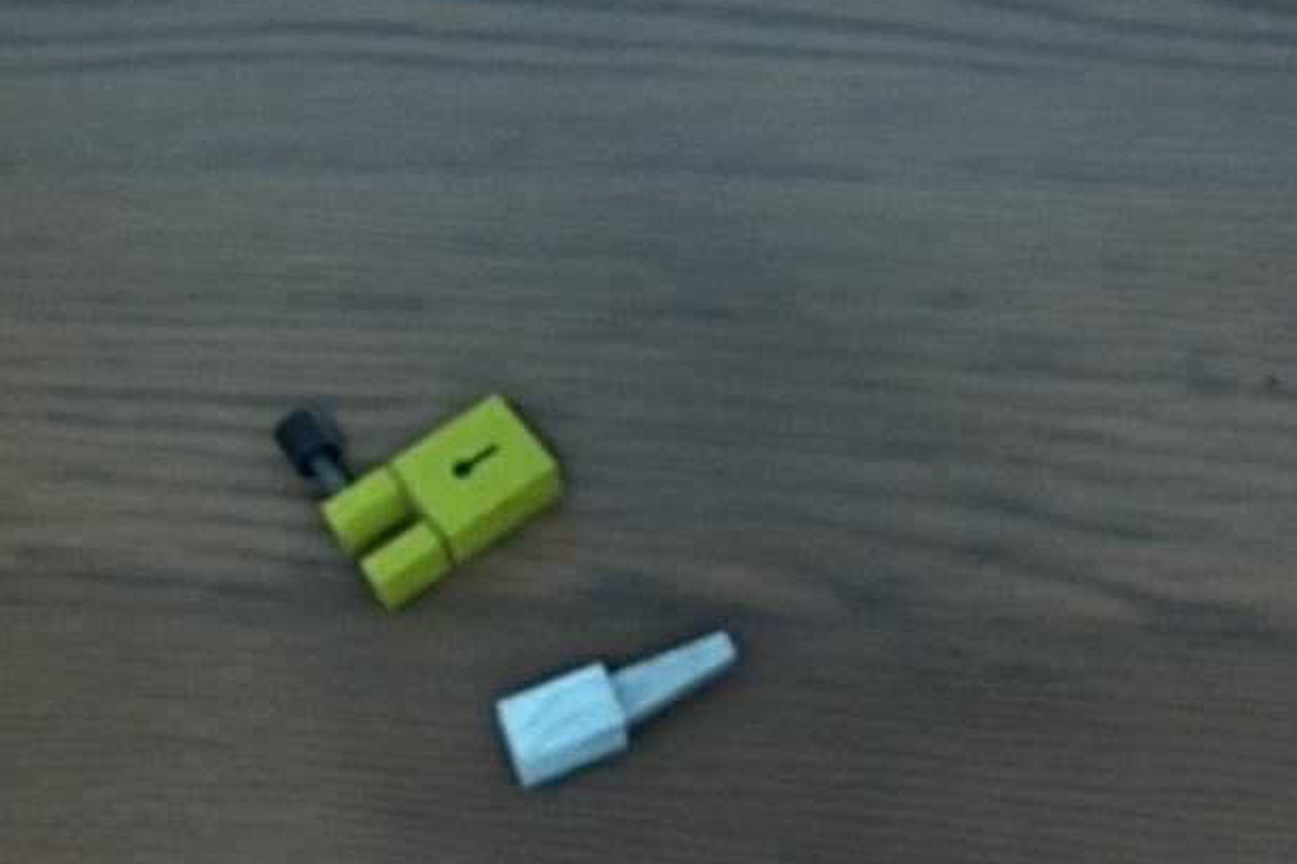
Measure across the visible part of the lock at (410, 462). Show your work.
True size: about 5.6 cm
Endpoints: (327, 519), (502, 401)
Size in pixels = sqrt((502 - 327)^2 + (519 - 401)^2) = 211 px
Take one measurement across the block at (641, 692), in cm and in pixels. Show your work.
True size: about 5.8 cm
Endpoints: (509, 745), (734, 656)
Size in pixels = sqrt((734 - 509)^2 + (745 - 656)^2) = 242 px
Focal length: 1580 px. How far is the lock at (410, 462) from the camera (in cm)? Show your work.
Depth = focal length * true size / size in pixels = 1580 * 5.6 / 211 = 41.9 cm
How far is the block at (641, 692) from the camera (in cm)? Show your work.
Depth = focal length * true size / size in pixels = 1580 * 5.8 / 242 = 37.9 cm
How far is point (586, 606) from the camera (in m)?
0.405
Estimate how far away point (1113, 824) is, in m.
0.356
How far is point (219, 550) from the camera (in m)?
0.426
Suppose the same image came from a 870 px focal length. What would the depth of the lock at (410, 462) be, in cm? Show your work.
Depth = focal length * true size / size in pixels = 870 * 5.6 / 211 = 23.1 cm
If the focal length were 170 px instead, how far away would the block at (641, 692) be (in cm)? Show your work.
Depth = focal length * true size / size in pixels = 170 * 5.8 / 242 = 4.1 cm
